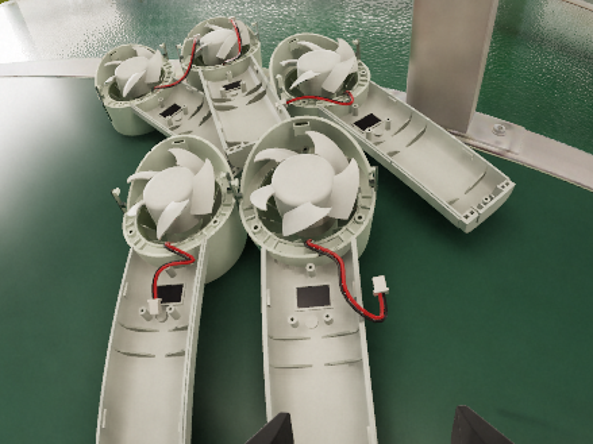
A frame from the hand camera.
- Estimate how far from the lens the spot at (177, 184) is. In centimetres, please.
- 19.6 centimetres
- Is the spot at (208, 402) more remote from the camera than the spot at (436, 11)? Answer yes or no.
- no
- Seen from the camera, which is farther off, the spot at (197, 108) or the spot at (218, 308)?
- the spot at (197, 108)
